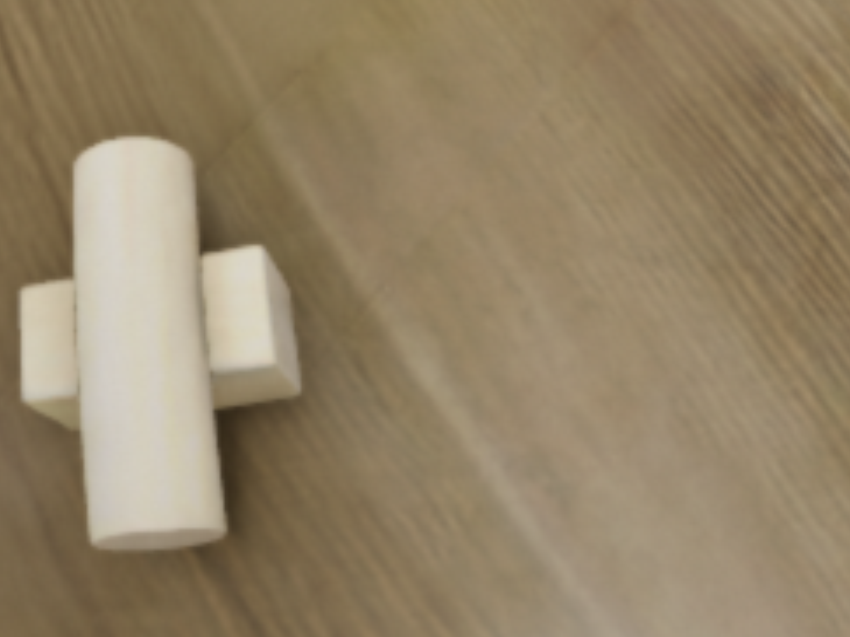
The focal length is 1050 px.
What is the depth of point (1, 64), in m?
0.294
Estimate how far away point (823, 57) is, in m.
0.280
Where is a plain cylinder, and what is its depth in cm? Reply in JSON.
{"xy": [152, 428], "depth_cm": 20.4}
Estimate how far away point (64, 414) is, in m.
0.233
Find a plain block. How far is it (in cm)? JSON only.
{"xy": [257, 288], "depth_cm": 22.8}
